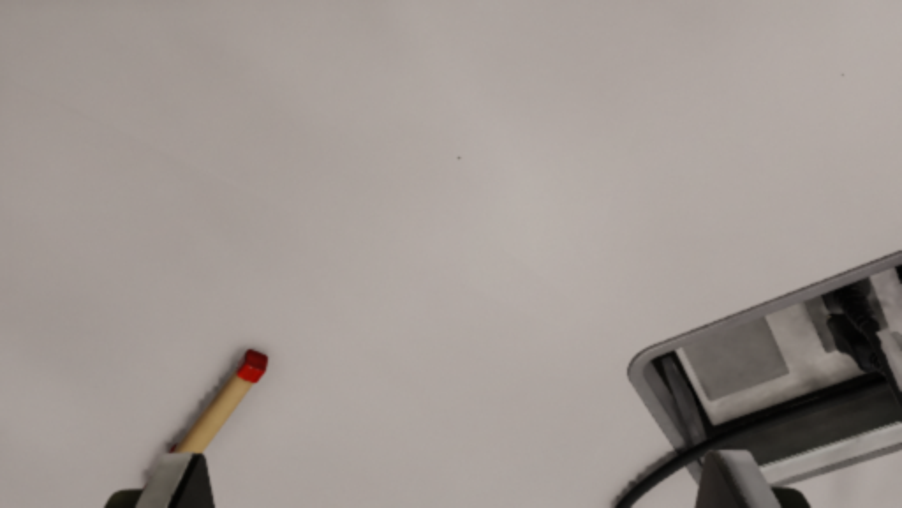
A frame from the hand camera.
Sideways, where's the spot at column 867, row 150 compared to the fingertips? Estimate: 0.162 metres to the right.
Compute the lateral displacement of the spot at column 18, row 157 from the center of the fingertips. Around 0.163 metres to the left.
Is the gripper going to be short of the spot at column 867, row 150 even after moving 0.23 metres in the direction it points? No.
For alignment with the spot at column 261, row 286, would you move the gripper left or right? From what I can see, left.
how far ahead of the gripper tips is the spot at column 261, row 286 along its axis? 0.181 metres from the fingertips.
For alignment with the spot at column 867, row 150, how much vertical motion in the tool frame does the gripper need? 0.002 metres up in the wrist view.
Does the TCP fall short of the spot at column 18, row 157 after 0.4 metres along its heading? No.
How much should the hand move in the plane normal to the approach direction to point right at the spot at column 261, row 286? Move the gripper 0.084 metres to the left and 0.062 metres down.
